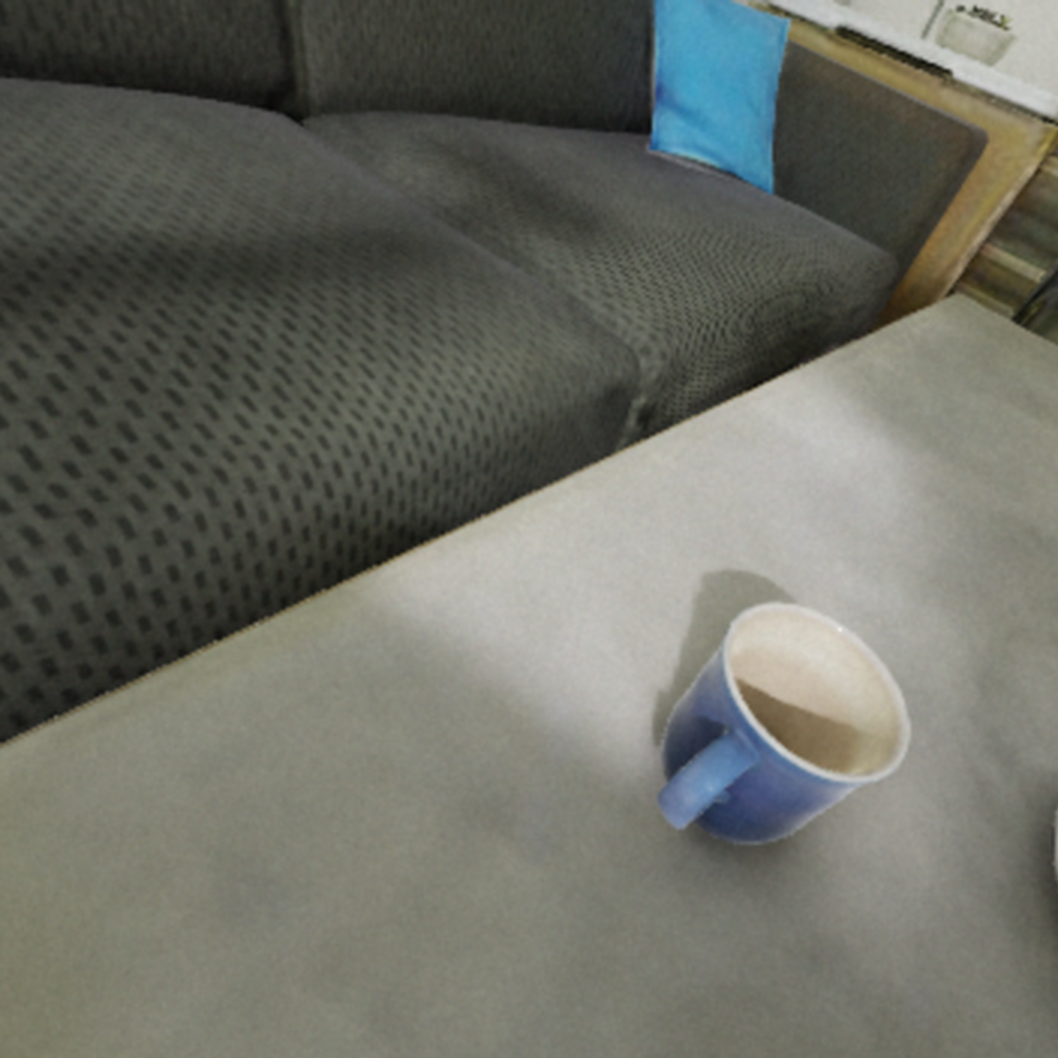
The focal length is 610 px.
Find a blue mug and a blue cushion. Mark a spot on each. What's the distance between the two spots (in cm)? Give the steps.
Blue mug: at (810, 695), depth ≈ 22.5 cm
Blue cushion: at (698, 76), depth ≈ 95.9 cm
Gap in the image plane ≈ 78.9 cm
Depth gap = 95.9 − 22.5 = 73.4 cm
Distance = √(gap in the image plane² + depth gap²) = √(78.9² + 73.4²) = 107.8 cm
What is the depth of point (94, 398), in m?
0.279
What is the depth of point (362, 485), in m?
0.340
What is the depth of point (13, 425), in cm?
25.6
